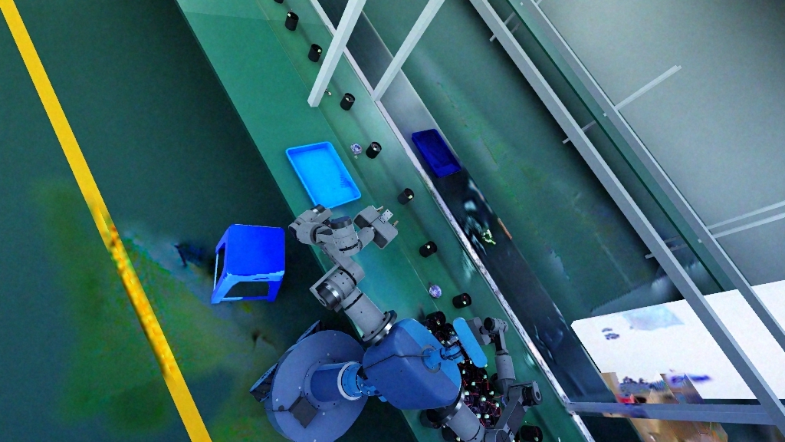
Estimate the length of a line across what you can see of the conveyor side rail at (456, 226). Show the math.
Actual span ≈ 234.6 cm
Endpoints: (377, 101), (567, 403)
Span in the image = √((567 - 377)² + (403 - 101)²) = 357 px
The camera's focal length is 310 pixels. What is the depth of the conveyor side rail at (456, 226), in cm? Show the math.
Depth = focal length · actual span / span in the image = 310 · 234.6 / 357 = 203.7 cm
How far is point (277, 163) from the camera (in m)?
1.628
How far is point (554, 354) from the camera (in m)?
2.078
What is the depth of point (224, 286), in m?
1.665
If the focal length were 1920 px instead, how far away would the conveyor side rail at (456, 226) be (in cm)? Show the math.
Depth = focal length · actual span / span in the image = 1920 · 234.6 / 357 = 1261.7 cm
